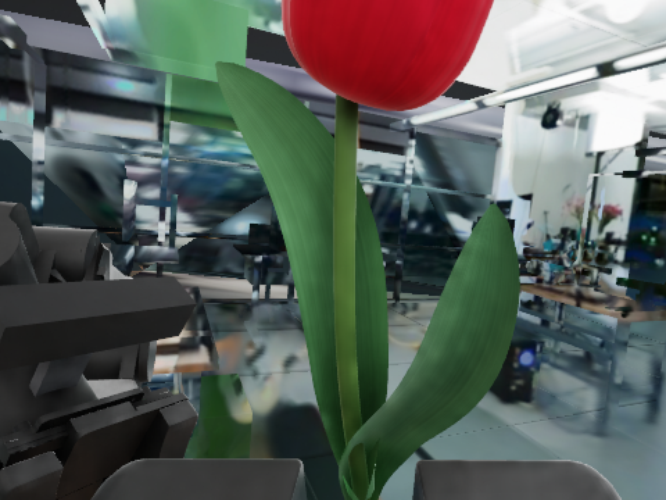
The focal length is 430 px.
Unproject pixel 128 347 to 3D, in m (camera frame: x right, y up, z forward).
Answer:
(-0.237, -0.115, 0.533)

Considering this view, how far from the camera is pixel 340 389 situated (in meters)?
0.10

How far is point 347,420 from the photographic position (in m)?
0.10

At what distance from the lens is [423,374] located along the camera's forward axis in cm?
7.5

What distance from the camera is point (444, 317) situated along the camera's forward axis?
6.1 centimetres

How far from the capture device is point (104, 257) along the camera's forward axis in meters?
0.34

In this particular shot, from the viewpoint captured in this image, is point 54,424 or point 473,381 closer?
point 473,381

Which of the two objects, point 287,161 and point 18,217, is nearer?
point 287,161

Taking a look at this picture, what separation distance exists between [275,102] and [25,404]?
236 mm

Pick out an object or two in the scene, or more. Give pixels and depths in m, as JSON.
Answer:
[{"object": "red tulip flower", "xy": [425, 43], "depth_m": 0.067}]

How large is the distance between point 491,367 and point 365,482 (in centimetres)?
6.2

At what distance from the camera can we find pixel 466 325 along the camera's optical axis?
0.07 meters

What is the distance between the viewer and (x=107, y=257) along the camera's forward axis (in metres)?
0.35

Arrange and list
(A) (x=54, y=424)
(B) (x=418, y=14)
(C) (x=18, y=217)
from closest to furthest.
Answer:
1. (B) (x=418, y=14)
2. (A) (x=54, y=424)
3. (C) (x=18, y=217)

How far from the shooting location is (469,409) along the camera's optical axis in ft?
0.27

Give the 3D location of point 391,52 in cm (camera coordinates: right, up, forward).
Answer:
(0.9, 3.0, 6.6)

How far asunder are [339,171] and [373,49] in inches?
1.00

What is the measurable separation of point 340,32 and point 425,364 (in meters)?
0.05
